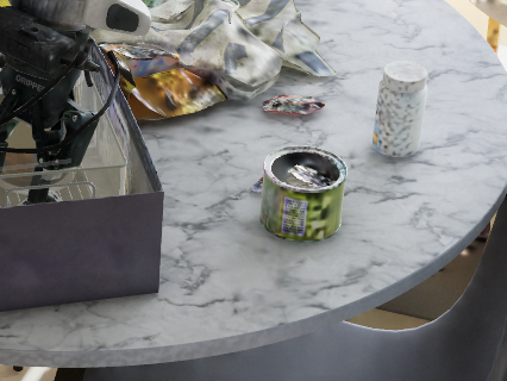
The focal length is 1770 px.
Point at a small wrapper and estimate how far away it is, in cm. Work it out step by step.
Pixel: (307, 105)
Edge pixels: (263, 105), (324, 105)
Span in pixels = 324 - 263 = 61 px
True span ≈ 7.0 cm
Depth = focal length * true span / span in pixels = 1770 * 7.0 / 61 = 203.1 cm
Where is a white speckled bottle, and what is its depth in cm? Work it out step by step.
Pixel: (406, 136)
Edge pixels: (374, 116), (422, 123)
Span in pixels = sqrt((422 - 374)^2 + (123 - 116)^2) = 49 px
True span ≈ 5.1 cm
Depth = focal length * true span / span in pixels = 1770 * 5.1 / 49 = 184.2 cm
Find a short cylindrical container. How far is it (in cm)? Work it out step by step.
Pixel: (288, 206)
Edge pixels: (262, 191), (343, 197)
Span in pixels = sqrt((343 - 262)^2 + (197 - 191)^2) = 81 px
True span ≈ 8.2 cm
Depth = focal length * true span / span in pixels = 1770 * 8.2 / 81 = 179.2 cm
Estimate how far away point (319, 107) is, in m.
1.98
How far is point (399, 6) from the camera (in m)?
2.23
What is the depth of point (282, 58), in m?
2.05
